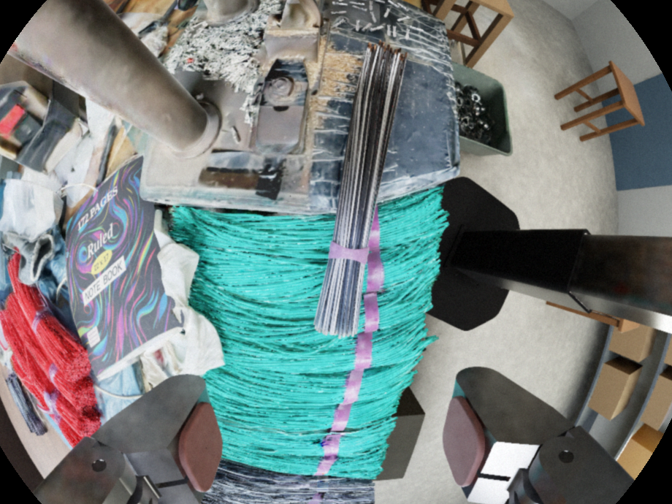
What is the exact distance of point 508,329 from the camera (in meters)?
1.207

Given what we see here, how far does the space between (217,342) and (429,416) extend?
1.446 meters

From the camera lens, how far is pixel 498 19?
0.630 m

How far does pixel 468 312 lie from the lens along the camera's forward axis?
0.896m

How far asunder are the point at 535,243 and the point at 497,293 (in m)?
0.482

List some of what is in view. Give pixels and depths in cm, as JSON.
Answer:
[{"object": "notebook", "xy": [104, 276], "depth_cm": 20.7}, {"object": "crumpled white package", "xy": [39, 217], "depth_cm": 17.8}]

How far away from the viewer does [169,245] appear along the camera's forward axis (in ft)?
0.615

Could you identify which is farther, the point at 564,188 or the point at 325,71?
the point at 564,188

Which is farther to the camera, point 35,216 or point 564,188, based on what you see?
point 564,188

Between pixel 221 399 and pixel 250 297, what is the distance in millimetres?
127

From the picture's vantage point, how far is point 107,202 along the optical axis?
230 mm

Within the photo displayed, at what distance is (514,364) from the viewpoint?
4.030 feet

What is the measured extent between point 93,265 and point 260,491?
14.17 inches

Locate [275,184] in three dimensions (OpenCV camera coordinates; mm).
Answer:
(-50, -55, 205)

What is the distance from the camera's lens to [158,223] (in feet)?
0.693

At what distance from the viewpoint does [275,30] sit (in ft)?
0.503

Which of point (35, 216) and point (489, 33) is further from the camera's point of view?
point (489, 33)

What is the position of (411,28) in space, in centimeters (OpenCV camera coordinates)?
(8.3, -23.9, 20.0)
